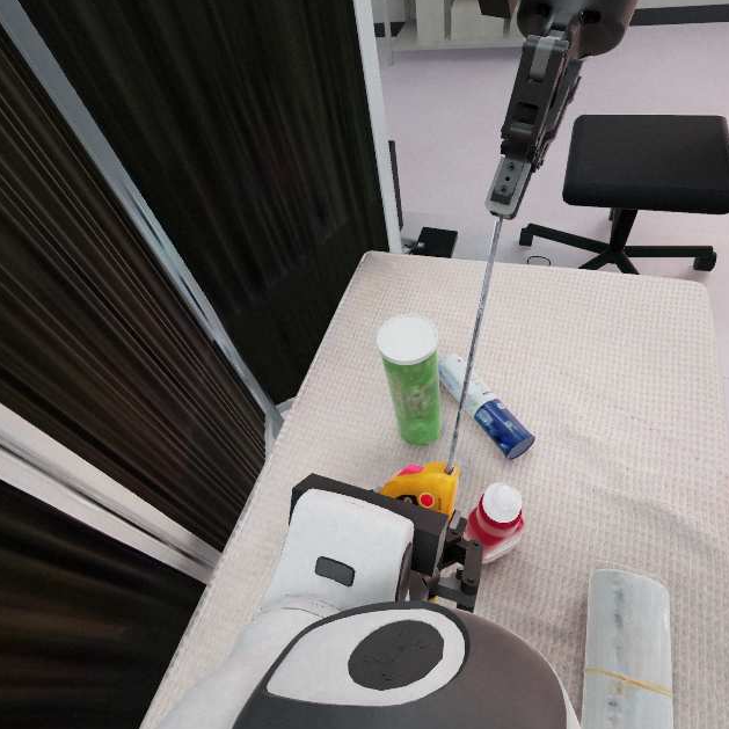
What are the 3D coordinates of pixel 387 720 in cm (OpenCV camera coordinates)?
(0.6, 9.7, 12.7)

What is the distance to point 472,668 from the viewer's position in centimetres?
13.9

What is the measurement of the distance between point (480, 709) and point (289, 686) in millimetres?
63

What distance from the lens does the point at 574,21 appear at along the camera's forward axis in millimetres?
296

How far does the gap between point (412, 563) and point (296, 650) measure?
0.097m

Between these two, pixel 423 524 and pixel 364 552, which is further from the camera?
pixel 423 524

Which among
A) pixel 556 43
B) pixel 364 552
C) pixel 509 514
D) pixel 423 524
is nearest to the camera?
pixel 364 552

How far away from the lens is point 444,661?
0.471 feet

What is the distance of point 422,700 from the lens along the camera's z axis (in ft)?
0.423

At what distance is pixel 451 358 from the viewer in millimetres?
697

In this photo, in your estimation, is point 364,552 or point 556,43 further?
point 556,43

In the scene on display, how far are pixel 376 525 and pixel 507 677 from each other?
4.14 inches

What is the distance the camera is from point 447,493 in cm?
39.1

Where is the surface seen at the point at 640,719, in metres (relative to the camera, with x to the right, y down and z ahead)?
(0.243, 0.313, 0.411)

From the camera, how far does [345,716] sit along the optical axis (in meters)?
0.131

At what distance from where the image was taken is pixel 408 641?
15.6cm

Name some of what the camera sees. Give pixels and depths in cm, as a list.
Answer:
- yellow tape measure [432,482]: 39.4 cm

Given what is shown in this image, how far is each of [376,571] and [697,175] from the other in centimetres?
151.3
